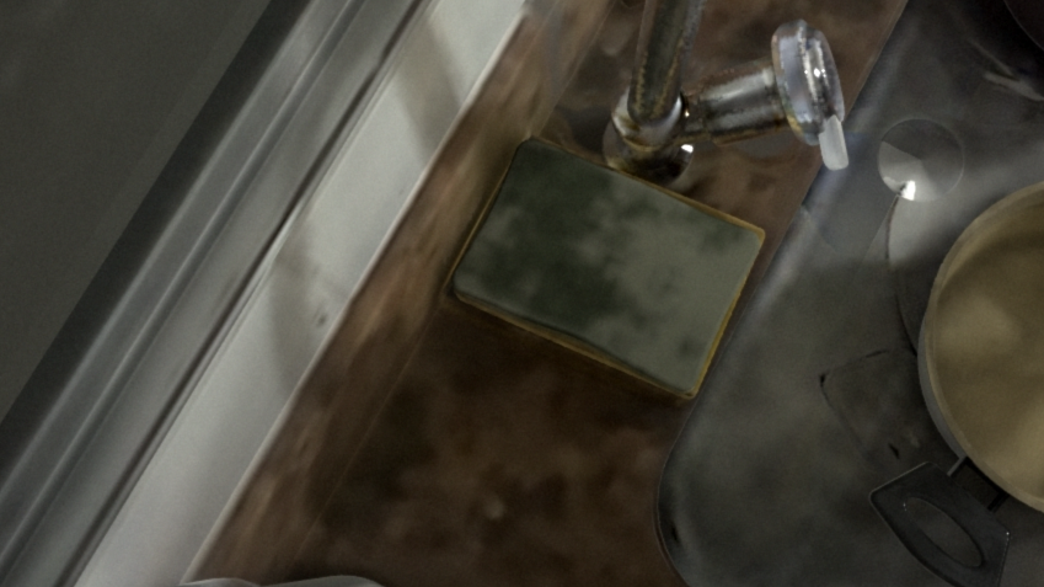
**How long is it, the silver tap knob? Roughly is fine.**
6 cm

